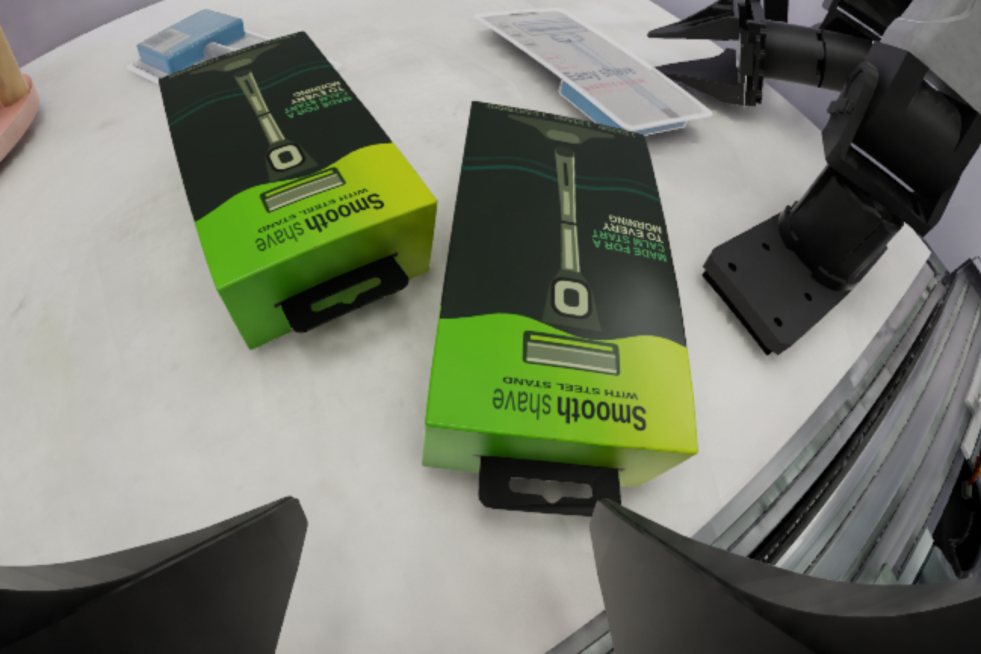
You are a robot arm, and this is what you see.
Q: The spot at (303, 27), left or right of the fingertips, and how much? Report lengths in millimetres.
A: Roughly 144 mm to the left for the spot at (303, 27).
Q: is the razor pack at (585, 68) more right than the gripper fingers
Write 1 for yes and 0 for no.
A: 1
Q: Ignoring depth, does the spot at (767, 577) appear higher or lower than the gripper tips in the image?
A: The spot at (767, 577) is lower in the image.
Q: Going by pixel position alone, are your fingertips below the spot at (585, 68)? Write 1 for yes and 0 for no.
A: 1.
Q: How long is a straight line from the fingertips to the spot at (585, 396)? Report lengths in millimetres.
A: I'd put it at 73 mm.
